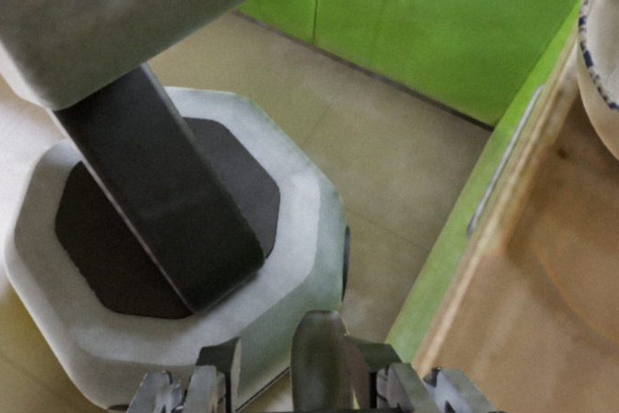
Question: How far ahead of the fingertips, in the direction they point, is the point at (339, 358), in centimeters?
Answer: 2.4 centimeters

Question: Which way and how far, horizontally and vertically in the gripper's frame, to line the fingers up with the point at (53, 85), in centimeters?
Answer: Left 13.2 centimeters, up 11.9 centimeters

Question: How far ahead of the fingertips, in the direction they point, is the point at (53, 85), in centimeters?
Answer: 9.2 centimeters

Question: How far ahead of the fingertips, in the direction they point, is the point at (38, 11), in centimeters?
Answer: 6.4 centimeters

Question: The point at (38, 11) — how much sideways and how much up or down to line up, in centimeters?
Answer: Left 12.7 centimeters, up 15.2 centimeters

